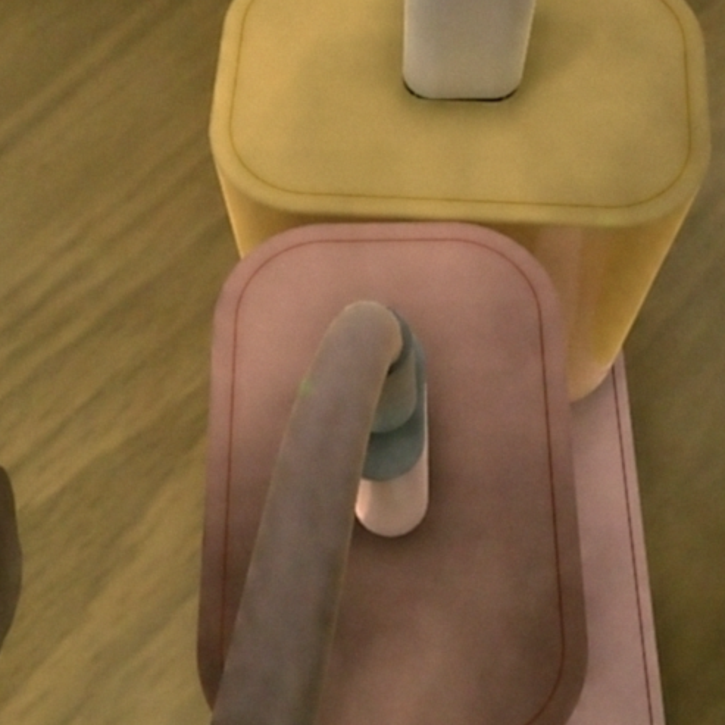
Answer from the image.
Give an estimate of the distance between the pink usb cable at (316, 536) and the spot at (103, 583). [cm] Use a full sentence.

The estimated distance from the spot at (103, 583) to the pink usb cable at (316, 536) is 12.1 cm.

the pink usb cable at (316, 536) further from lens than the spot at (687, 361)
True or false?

False.

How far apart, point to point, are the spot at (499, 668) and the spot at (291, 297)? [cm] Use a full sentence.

The spot at (291, 297) lies at a distance from the spot at (499, 668) of about 3.3 cm.

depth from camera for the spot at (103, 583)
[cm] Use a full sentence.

Measured from the camera, the spot at (103, 583) is 14.9 cm away.

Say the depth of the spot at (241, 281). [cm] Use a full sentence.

Seen from the camera, the spot at (241, 281) lies at a depth of 8.7 cm.

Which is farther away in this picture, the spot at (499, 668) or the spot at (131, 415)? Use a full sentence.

Between the spot at (499, 668) and the spot at (131, 415), the object deeper in the scene is the spot at (131, 415).

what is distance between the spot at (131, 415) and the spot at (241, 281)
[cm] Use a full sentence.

Measured point to point, the spot at (131, 415) and the spot at (241, 281) are 7.7 cm apart.

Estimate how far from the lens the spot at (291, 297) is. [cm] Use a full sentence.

Looking through the camera, the spot at (291, 297) is about 8.6 cm away.

